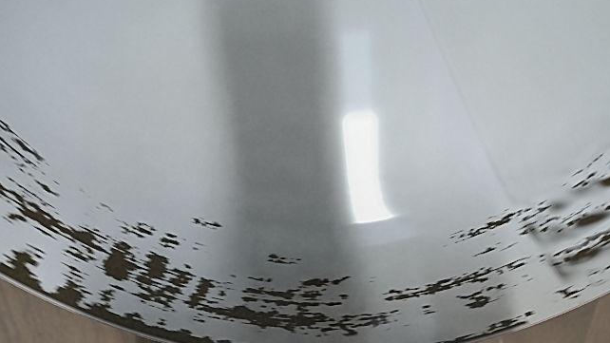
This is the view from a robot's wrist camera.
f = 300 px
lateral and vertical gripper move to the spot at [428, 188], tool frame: 3.0 cm right, 4.8 cm up.
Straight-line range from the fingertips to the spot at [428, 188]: 5.8 cm.
